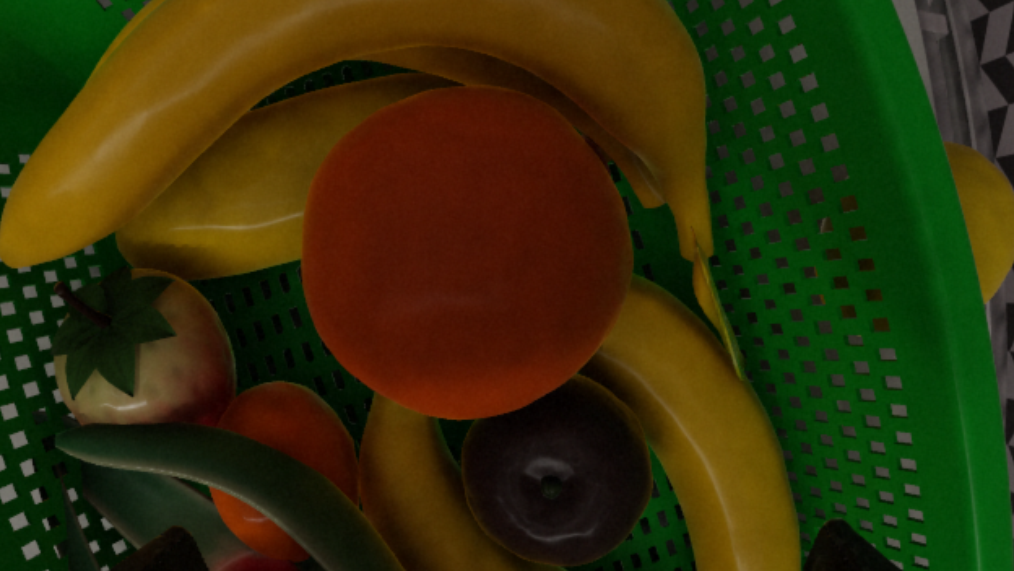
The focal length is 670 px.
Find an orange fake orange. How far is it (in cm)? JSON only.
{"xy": [450, 189], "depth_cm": 11.4}
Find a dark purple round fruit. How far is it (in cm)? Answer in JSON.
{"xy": [582, 466], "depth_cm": 16.4}
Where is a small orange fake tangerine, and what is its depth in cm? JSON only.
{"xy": [307, 431], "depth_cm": 17.2}
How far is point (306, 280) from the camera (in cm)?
13.0
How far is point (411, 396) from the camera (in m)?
0.132
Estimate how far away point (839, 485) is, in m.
0.242
